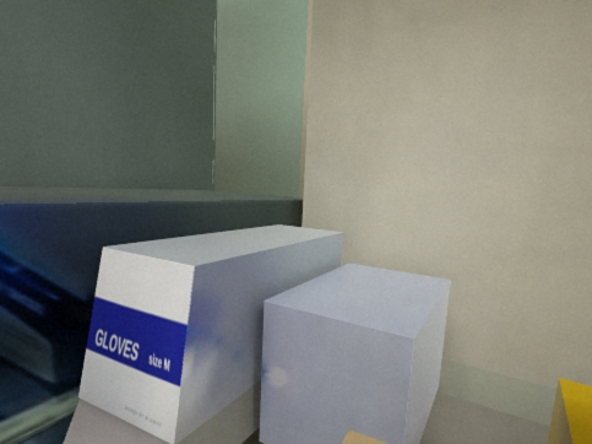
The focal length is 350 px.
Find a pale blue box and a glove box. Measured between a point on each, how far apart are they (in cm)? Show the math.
Pale blue box: at (320, 384), depth ≈ 21.6 cm
Glove box: at (199, 315), depth ≈ 19.3 cm
Difference across the image ≈ 8.3 cm
Depth difference = 21.6 - 19.3 = 2.3 cm
Straight-line distance = √(difference across the image² + depth difference²) = √(8.3² + 2.3²) = 8.6 cm
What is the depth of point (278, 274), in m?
0.260
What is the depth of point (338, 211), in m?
0.430
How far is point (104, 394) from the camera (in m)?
0.215
